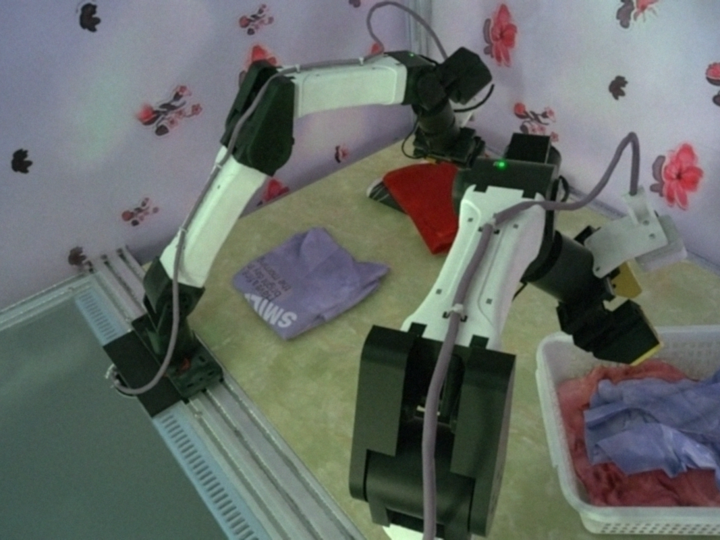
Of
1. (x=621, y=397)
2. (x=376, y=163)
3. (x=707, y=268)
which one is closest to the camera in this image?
(x=621, y=397)

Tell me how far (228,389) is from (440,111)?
52.3 cm

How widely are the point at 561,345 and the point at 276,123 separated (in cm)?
46.8

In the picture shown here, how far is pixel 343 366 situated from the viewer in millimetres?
1048

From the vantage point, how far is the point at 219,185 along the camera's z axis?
948 mm

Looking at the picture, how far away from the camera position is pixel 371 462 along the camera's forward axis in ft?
1.45

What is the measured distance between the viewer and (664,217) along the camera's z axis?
646 millimetres

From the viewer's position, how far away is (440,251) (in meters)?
1.20

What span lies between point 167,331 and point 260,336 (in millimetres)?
158

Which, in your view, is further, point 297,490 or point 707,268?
point 707,268

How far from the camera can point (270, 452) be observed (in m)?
0.95

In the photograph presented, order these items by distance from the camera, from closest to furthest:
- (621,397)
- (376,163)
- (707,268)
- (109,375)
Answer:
(621,397) < (109,375) < (707,268) < (376,163)

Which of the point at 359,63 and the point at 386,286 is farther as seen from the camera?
the point at 386,286

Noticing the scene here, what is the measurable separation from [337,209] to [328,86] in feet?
1.42

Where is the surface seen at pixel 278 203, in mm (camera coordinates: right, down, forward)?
(-162, -131, 1387)

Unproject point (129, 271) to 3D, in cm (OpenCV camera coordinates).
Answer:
(-42.0, 0.3, 127.0)

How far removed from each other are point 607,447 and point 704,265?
20.11 inches

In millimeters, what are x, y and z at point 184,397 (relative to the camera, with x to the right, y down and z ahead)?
(-257, 186, 1025)

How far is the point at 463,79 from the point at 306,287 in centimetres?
40.0

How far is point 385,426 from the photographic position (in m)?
0.43

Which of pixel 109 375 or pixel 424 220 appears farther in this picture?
pixel 424 220

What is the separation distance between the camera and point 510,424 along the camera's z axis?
37.20 inches

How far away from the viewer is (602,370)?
91.3 centimetres
